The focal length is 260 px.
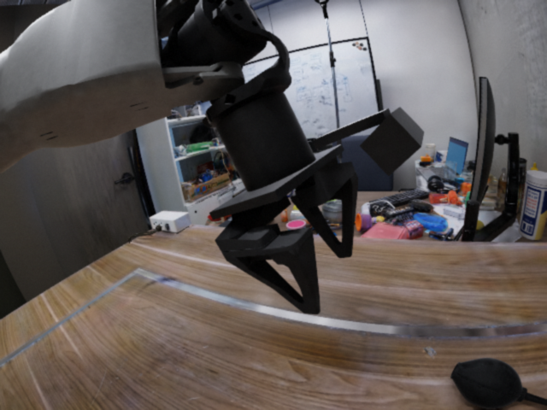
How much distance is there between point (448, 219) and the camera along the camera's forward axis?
0.825 m

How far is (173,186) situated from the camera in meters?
1.867

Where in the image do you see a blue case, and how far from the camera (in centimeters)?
[438, 225], 75.7 centimeters

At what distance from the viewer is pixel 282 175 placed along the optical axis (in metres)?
0.163

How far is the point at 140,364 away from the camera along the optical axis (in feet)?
0.929

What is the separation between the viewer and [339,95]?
5.939ft

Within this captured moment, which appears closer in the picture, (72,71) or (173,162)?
(72,71)

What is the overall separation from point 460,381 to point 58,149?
6.686 ft

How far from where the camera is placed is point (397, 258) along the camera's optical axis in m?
0.446

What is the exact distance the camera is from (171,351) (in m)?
0.309

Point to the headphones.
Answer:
[438, 181]

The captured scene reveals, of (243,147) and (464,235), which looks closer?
(243,147)

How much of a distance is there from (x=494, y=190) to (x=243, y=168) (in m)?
1.484

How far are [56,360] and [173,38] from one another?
50.3 centimetres

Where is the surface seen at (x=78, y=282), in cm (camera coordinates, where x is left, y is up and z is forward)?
(51.6, -20.4, 51.4)

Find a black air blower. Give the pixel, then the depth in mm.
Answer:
(498, 384), 126 mm

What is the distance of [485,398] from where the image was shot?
12.8cm

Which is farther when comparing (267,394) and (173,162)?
(173,162)

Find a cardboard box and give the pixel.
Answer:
[202, 188]

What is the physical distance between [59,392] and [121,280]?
1.067ft

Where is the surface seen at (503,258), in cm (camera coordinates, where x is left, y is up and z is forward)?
(-44.8, -10.4, 34.5)
